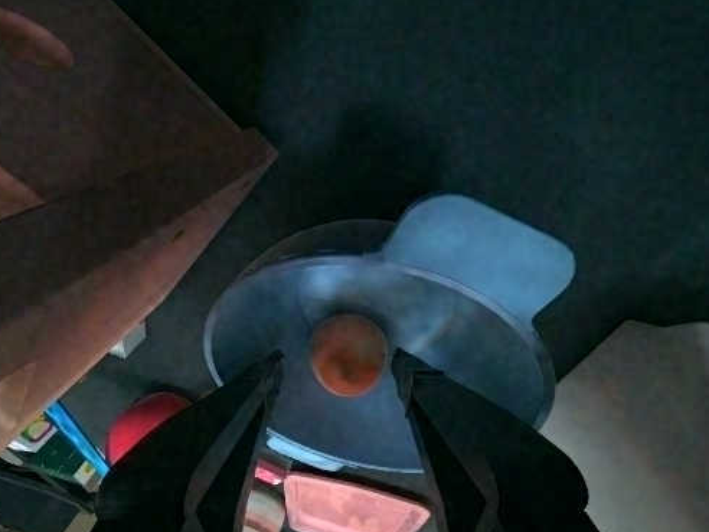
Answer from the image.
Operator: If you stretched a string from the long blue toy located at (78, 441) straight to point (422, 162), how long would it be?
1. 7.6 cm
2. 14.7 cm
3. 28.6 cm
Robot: 3
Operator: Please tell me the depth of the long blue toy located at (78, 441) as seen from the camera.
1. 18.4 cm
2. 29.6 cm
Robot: 1
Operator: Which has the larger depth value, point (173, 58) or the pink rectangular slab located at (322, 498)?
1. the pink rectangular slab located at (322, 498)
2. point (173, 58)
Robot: 1
